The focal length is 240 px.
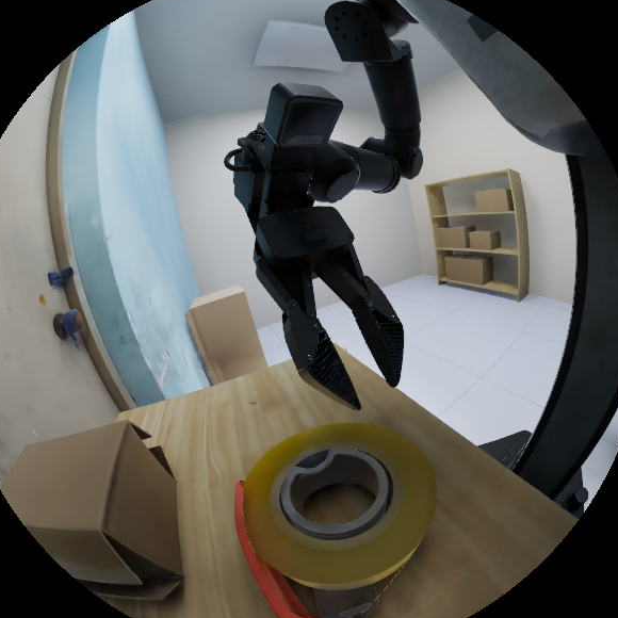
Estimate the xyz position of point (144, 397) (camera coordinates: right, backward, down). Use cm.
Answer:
(-49.0, -56.0, 26.5)

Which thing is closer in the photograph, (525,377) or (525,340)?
(525,377)

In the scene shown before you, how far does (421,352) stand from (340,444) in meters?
1.702

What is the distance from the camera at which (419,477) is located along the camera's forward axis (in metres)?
0.117

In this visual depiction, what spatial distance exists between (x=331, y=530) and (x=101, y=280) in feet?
2.276

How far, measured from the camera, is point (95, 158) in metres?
0.376

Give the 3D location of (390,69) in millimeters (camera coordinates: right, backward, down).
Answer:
(132, -224, -374)

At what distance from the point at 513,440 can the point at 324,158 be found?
897 millimetres

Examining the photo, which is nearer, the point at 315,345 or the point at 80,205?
the point at 315,345

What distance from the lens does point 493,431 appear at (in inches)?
31.49

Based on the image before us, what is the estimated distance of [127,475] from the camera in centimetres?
10.9

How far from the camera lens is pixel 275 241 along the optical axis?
179mm

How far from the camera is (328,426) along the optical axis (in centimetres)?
18.6

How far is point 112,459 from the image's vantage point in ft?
0.345

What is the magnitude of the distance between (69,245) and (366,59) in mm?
745

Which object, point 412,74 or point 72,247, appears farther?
point 72,247

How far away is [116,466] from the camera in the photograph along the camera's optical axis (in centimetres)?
10.4
